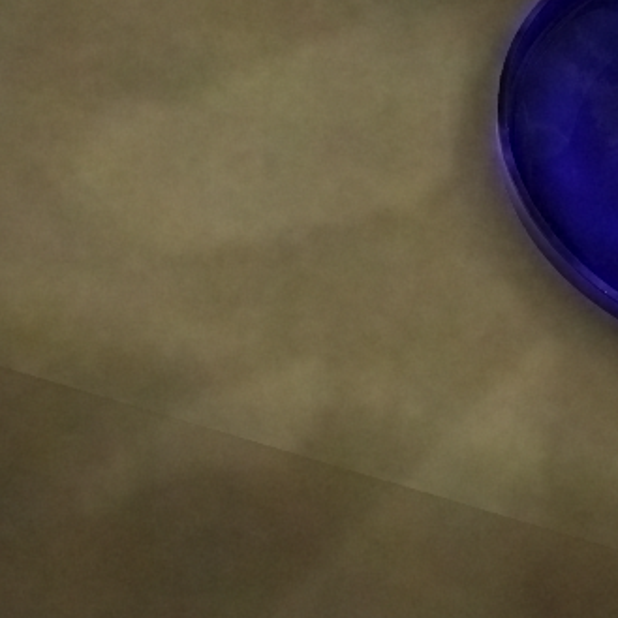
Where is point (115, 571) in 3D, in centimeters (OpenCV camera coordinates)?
(-2.6, 3.6, 15.4)

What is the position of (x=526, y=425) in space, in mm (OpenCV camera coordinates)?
(32, 17, 162)

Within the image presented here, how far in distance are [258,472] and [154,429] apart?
17 millimetres

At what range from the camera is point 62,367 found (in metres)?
0.169

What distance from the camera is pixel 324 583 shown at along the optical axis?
0.152 m

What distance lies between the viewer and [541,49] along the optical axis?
19.4 cm

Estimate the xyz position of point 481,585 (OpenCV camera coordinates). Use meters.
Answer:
(0.024, 0.037, 0.151)

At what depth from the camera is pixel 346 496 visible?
158mm

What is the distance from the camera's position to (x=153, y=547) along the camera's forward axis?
6.11 inches

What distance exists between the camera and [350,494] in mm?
158

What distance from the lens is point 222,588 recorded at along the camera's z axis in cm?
15.2

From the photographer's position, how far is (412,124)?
0.188m

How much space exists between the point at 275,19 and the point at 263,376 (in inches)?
2.77

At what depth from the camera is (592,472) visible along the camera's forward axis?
15.9 cm
